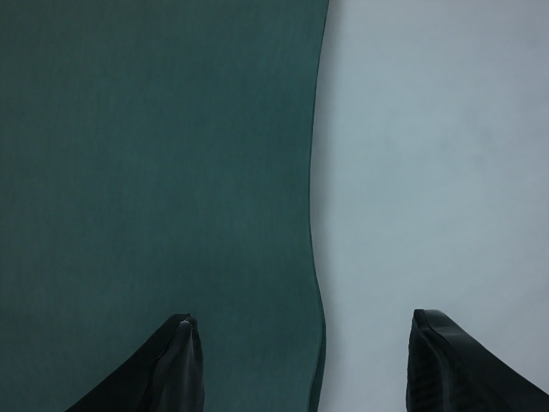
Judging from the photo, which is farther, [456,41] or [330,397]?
[330,397]

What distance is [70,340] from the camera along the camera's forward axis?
0.157m

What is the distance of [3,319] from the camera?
0.518 feet

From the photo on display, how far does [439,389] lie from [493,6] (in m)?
0.100

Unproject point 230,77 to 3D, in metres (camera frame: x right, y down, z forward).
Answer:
(-0.011, -0.033, 0.145)

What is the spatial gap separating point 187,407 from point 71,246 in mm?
69

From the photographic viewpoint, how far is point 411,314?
166mm

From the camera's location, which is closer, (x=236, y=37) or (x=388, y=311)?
(x=236, y=37)

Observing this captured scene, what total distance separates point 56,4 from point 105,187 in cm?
4.7

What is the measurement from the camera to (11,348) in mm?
160

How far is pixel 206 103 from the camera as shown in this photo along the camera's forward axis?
147mm

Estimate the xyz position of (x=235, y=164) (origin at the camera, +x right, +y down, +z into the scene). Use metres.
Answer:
(-0.010, -0.011, 0.149)

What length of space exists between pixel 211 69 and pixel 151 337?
0.073m

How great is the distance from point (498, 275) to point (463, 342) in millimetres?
76

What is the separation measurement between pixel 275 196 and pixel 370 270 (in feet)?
0.123

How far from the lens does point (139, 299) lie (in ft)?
0.503

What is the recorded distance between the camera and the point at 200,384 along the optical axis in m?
0.113

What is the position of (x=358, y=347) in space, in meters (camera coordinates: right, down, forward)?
(0.025, 0.042, 0.169)

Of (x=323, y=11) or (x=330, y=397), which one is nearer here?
(x=323, y=11)

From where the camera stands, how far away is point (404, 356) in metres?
0.169

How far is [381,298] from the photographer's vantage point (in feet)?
0.543
